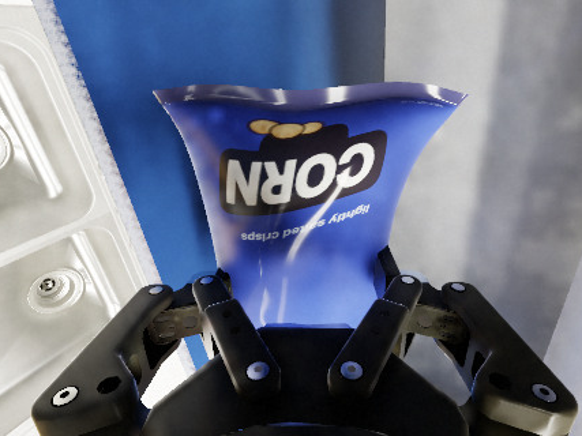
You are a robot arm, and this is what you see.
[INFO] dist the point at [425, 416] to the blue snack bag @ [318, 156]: 88 millimeters.
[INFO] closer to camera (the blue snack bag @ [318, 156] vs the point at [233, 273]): The blue snack bag @ [318, 156].
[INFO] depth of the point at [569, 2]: 273 millimeters.
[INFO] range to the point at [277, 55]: 244 millimeters.
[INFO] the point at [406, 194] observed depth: 446 millimeters.
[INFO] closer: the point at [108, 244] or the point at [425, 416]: The point at [425, 416].
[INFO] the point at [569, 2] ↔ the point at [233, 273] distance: 359 millimeters.
